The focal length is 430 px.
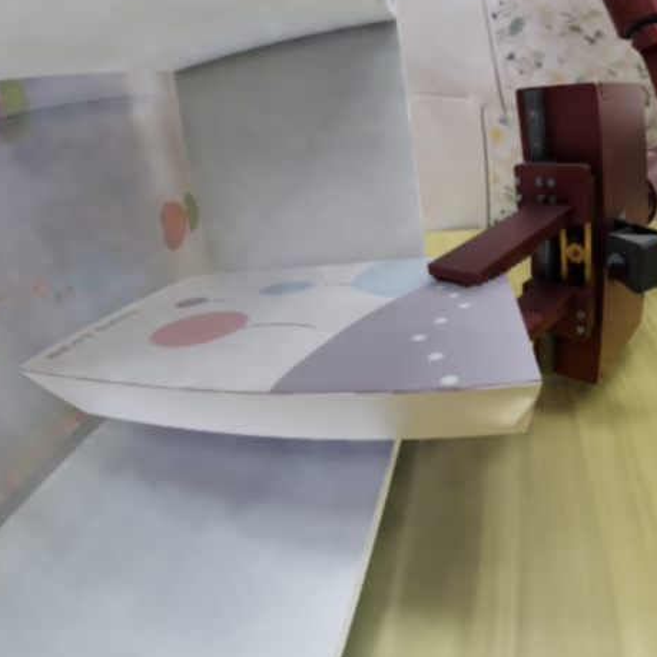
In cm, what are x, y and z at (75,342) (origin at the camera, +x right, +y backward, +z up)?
(-10.2, -15.5, -1.0)

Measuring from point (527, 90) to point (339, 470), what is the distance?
0.18 metres

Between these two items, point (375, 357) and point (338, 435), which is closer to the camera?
point (375, 357)

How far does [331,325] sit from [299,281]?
6.8cm

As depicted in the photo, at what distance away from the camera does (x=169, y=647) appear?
99mm

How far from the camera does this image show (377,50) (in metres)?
0.19

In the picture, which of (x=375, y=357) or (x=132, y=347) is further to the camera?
(x=132, y=347)

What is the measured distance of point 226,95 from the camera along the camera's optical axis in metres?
0.23

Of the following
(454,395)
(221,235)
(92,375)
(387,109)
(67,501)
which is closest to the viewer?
(454,395)

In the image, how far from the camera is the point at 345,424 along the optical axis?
0.11 meters

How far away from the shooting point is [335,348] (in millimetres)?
110

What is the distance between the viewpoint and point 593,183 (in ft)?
0.52

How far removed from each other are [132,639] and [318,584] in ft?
0.20

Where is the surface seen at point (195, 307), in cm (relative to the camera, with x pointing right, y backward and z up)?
(-5.6, -17.6, 0.8)

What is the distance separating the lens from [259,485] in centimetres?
15.7

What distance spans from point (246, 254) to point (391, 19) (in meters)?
0.17

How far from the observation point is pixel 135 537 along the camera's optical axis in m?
0.14
